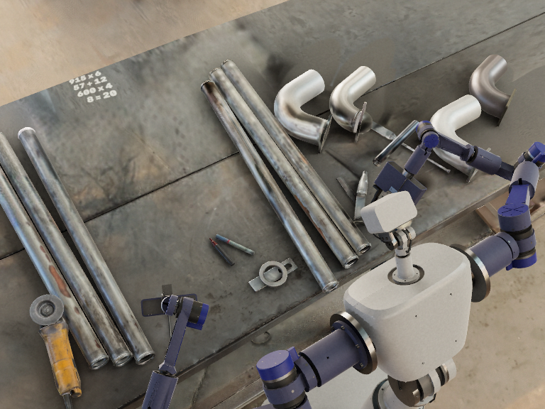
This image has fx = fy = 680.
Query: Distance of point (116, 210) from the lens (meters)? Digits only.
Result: 2.22
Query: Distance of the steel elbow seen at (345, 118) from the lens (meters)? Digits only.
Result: 2.44
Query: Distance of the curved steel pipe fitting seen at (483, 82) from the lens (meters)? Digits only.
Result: 2.60
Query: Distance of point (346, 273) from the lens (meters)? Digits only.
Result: 2.18
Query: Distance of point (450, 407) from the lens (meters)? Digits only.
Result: 2.92
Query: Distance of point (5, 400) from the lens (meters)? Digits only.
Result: 1.84
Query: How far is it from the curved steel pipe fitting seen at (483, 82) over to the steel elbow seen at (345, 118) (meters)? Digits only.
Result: 0.59
